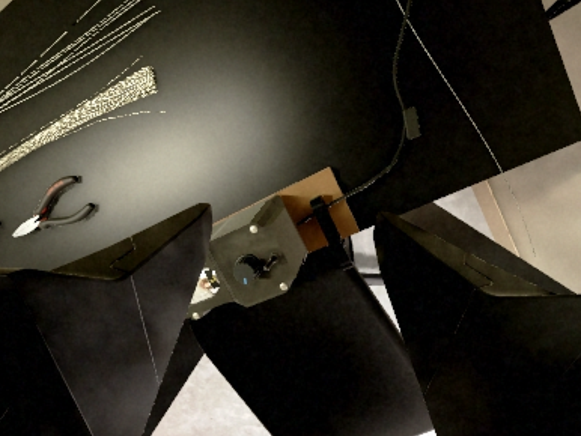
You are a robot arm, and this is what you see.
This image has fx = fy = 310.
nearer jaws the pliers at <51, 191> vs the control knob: control knob
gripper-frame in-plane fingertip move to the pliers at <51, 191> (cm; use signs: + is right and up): -28.7, -10.3
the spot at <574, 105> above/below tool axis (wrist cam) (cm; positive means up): 0.6
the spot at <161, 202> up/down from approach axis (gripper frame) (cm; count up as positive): -10.9
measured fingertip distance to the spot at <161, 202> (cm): 29.9
